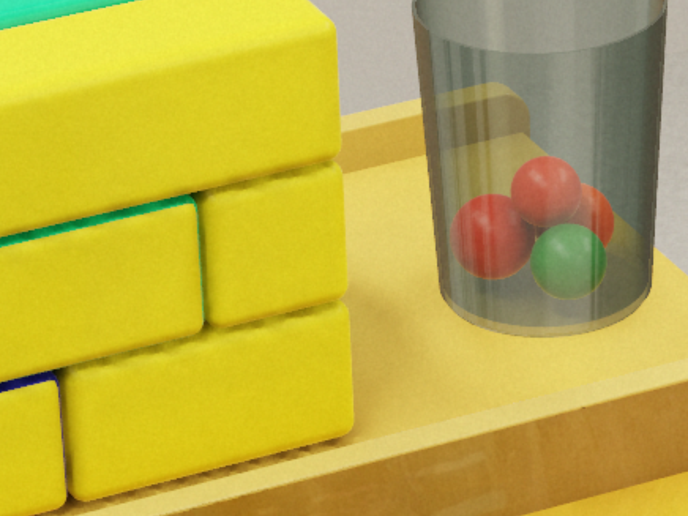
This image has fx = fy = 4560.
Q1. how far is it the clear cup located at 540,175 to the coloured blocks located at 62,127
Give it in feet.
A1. About 0.7 ft.

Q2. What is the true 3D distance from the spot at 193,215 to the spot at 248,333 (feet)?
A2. About 0.2 ft.

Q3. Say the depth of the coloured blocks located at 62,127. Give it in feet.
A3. About 5.2 ft.

